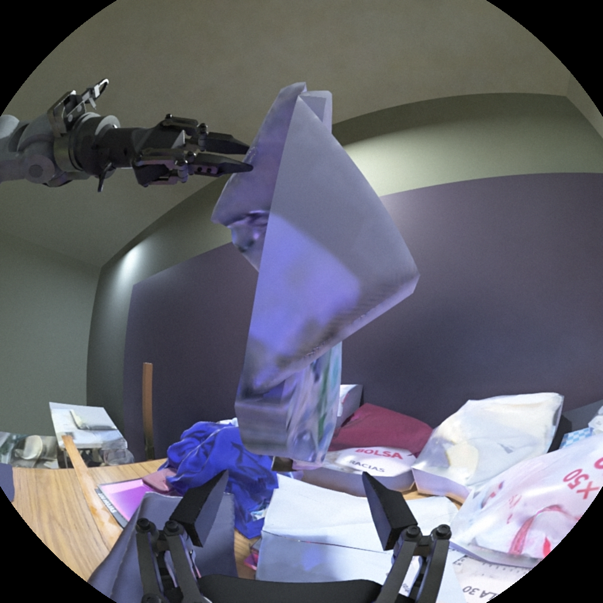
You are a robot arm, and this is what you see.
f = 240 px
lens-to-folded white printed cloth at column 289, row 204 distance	106 millimeters
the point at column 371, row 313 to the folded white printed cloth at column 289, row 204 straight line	61 millimeters
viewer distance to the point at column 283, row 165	116 millimeters
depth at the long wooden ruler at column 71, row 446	364 millimeters
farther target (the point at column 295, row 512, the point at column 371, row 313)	the point at column 295, row 512
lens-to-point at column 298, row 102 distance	133 millimeters
